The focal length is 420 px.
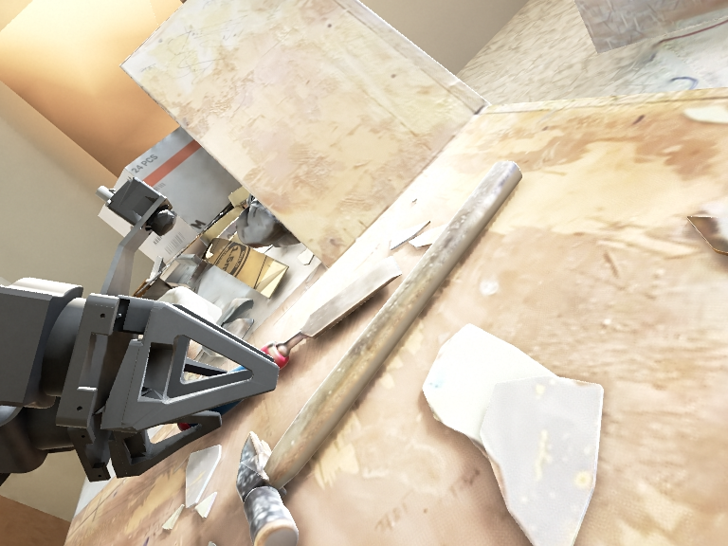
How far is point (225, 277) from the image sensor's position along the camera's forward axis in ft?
2.302

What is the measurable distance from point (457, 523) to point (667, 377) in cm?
10.8

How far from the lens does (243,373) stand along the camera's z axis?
294 millimetres

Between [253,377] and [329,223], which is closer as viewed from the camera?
[253,377]

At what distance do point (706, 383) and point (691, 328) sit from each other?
0.085 feet

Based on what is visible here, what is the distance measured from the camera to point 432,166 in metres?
0.452

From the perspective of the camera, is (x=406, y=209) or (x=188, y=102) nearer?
(x=406, y=209)

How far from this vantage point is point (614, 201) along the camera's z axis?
0.822 feet

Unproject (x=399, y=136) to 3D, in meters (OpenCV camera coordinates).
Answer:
(0.039, -0.152, 0.467)

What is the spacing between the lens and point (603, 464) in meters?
0.165

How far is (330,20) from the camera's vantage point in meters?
0.502

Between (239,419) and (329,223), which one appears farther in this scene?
(329,223)

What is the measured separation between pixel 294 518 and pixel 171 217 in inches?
7.78

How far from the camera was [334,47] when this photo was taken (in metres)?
0.495

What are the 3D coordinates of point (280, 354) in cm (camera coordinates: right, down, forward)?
(-7.3, 7.1, 36.5)

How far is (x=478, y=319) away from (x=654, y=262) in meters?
0.096

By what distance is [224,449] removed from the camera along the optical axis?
0.352 m
